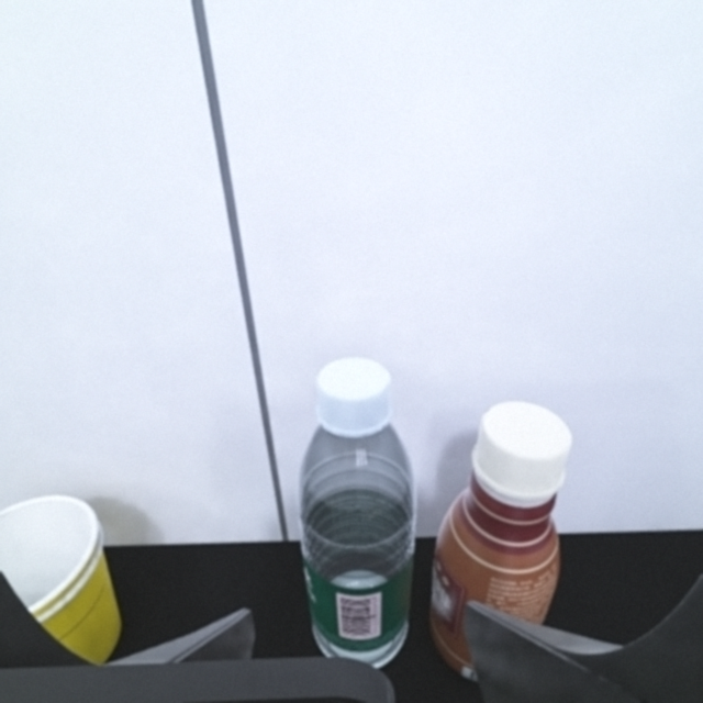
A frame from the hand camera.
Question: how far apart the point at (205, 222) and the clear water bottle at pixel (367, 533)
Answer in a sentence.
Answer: From the point at (205, 222) to the clear water bottle at pixel (367, 533) it is 15.6 centimeters.

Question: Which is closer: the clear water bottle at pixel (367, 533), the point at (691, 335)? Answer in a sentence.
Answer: Of the clear water bottle at pixel (367, 533) and the point at (691, 335), the one in front from the camera's view is the clear water bottle at pixel (367, 533).

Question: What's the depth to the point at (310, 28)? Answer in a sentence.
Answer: From the lens, the point at (310, 28) is about 17.1 centimeters away.

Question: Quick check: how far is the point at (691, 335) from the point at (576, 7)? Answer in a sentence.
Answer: The direct distance between the point at (691, 335) and the point at (576, 7) works out to 17.4 centimeters.

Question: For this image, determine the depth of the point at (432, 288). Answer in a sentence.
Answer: The camera is separated from the point at (432, 288) by 22.9 centimeters.

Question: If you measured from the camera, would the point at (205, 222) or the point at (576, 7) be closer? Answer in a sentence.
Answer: Comparing the point at (205, 222) and the point at (576, 7), the smaller distance from the camera belongs to the point at (576, 7).

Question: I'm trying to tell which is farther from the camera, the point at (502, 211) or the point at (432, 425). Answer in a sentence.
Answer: Depth comparison of the point at (502, 211) and the point at (432, 425): the farther is the point at (432, 425).

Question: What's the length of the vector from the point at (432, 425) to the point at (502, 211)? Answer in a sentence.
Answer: The distance of the point at (432, 425) from the point at (502, 211) is about 13.1 centimeters.

